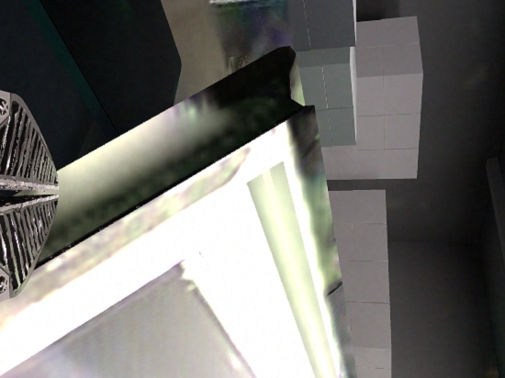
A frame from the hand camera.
In the wrist view, how should the gripper be shifted to sit in line with the point at x=96, y=196? I need it in millimeters. Count right and down as positive. -> [+15, +2]
In the wrist view, how should the gripper be shifted to sit in line with the point at x=295, y=294? I need it in millimeters. Positive means right and down. -> [+94, +67]
In the wrist view, how should the gripper be shifted to sit in line with the point at x=241, y=323? I need it in millimeters. Positive means right and down. -> [+60, +84]
